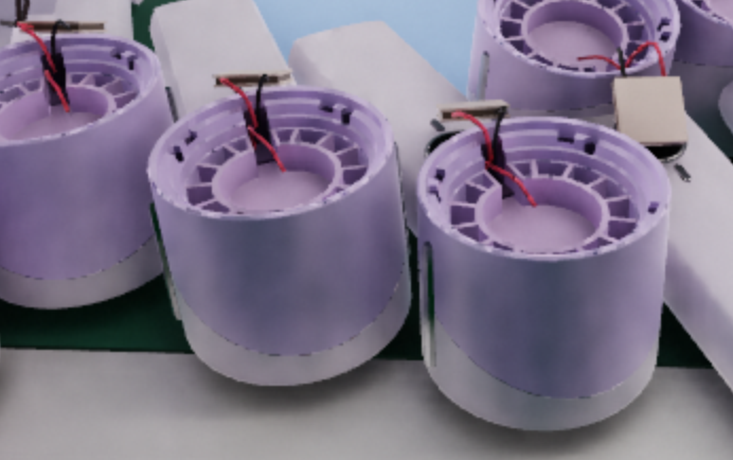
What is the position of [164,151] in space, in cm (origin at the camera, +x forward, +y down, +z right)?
(27.8, -2.1, -5.4)

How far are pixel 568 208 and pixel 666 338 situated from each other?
0.052 m

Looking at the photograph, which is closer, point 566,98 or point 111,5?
point 566,98

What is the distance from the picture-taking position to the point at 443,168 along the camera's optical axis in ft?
0.879

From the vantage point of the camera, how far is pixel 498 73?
308mm

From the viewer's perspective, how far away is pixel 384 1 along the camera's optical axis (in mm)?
428

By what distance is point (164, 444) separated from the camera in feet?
0.915

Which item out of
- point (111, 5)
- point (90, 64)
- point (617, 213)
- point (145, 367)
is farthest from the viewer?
point (111, 5)

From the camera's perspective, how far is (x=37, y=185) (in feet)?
0.912

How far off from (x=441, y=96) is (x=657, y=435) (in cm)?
12.5

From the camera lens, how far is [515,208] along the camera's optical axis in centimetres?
27.8

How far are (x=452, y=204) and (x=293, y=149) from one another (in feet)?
0.169

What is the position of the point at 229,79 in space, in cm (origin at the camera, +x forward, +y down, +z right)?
(30.1, -4.4, -4.0)

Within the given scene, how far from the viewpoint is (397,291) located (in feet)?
0.927

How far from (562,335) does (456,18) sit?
8.17 inches

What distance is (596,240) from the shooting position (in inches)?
9.84

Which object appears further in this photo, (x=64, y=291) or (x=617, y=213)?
(x=64, y=291)

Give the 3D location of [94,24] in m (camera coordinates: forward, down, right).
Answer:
(0.334, -0.067, -0.087)

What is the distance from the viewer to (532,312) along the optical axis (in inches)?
9.40

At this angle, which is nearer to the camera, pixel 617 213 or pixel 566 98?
pixel 617 213

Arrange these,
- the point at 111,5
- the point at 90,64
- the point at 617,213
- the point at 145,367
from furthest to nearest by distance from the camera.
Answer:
the point at 111,5 → the point at 90,64 → the point at 145,367 → the point at 617,213

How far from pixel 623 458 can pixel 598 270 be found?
6.1 cm

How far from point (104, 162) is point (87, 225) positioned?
0.019m
